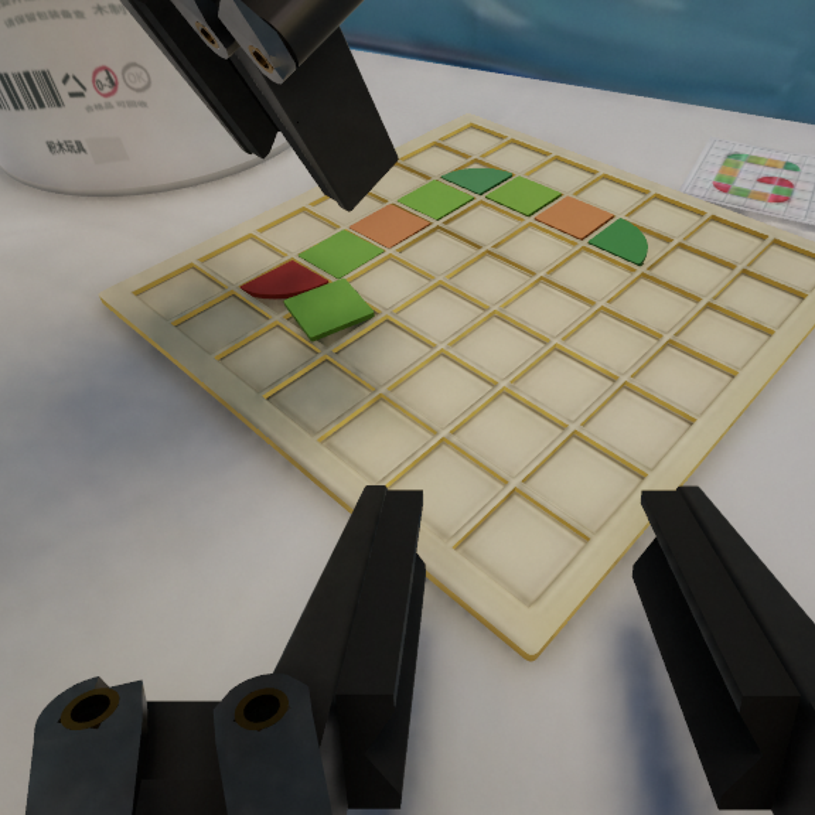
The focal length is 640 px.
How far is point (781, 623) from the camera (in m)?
0.09
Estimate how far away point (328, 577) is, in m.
0.10
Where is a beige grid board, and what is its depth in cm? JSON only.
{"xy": [546, 334], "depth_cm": 23.6}
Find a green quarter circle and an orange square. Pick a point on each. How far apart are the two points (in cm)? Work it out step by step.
Green quarter circle: pixel (628, 244), depth ≈ 27.5 cm
Orange square: pixel (579, 227), depth ≈ 28.4 cm
Gap in the image plane ≈ 2.2 cm
Depth gap = 28.4 - 27.5 = 0.9 cm
Straight-line distance = √(gap in the image plane² + depth gap²) = √(2.2² + 0.9²) = 2.4 cm
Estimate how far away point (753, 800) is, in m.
0.09
